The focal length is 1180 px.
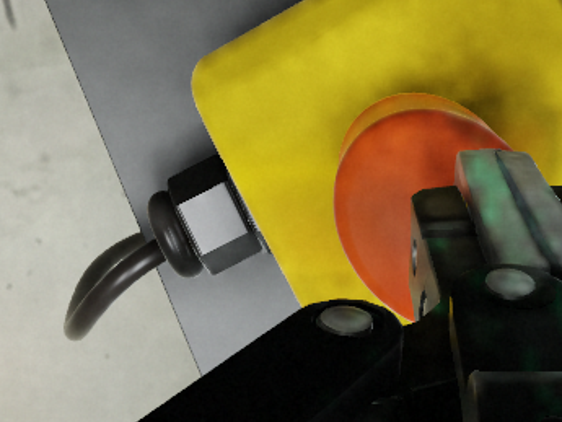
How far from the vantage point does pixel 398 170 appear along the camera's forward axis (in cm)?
18.7

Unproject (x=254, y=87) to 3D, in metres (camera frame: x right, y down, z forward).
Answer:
(-0.005, -0.024, 0.227)

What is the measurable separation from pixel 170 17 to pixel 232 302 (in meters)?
0.07

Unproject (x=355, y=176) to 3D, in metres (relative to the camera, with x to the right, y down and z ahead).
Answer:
(0.012, -0.005, 0.188)

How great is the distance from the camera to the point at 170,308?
3.880 feet

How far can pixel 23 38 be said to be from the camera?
1122 mm

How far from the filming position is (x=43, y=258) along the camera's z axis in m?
1.17

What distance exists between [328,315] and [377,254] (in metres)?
0.07

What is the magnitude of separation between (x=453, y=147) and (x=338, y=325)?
78 millimetres

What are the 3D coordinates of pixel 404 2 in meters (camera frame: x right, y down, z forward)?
(0.024, -0.040, 0.223)

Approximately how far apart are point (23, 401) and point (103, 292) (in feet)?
3.16

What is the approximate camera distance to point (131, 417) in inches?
47.48

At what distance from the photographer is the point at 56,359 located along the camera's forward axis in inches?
46.89

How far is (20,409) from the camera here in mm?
1201

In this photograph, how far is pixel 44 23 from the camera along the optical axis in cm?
112.0

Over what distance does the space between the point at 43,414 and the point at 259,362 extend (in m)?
1.13

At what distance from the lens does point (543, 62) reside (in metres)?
0.23
